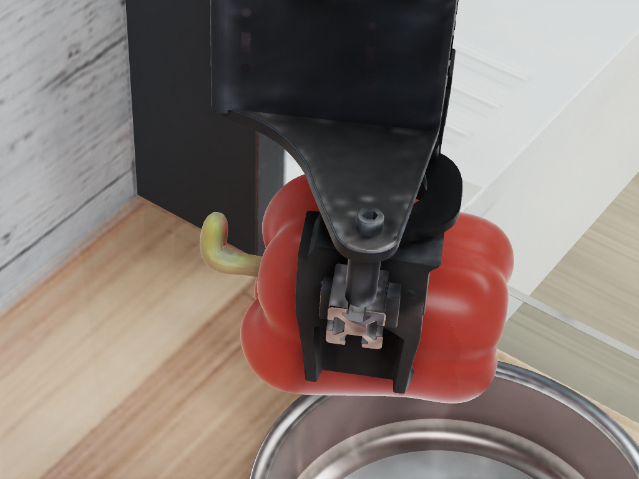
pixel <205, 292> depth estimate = 47cm
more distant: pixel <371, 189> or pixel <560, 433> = pixel <560, 433>
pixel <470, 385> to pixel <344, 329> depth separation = 5cm
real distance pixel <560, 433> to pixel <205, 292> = 12cm
